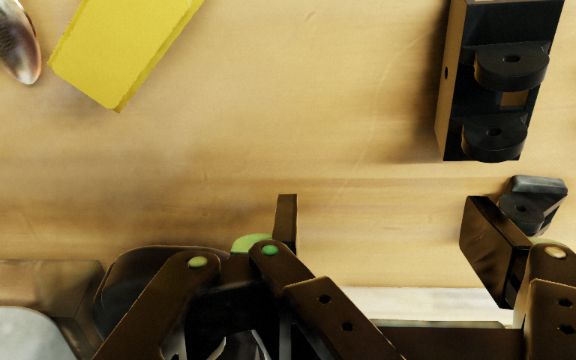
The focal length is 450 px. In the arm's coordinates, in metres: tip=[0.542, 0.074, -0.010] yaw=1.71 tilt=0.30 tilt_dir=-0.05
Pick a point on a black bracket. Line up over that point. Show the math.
Black bracket: pixel (481, 65)
Where the gripper would land: (364, 96)
Error right in the picture ~ 0.037 m
Error up in the picture ~ 0.041 m
Picture right, in the arm's axes = (cos(yaw), sin(yaw)) = (cos(1.71), sin(1.71)) = (-0.139, 0.990)
Picture up, in the arm's axes = (-sin(yaw), cos(yaw)) = (-0.990, -0.139)
Move = error right * picture right + error up * picture up = 0.037 * (-0.139, 0.990) + 0.041 * (-0.990, -0.139) = (-0.046, 0.031) m
Target = tip + move = (0.542, 0.074) + (-0.046, 0.031) = (0.496, 0.105) m
Distance to move = sqrt((-0.046)**2 + 0.031**2) = 0.055 m
Lined up already (within 0.02 m)? 0.055 >= 0.02, so no
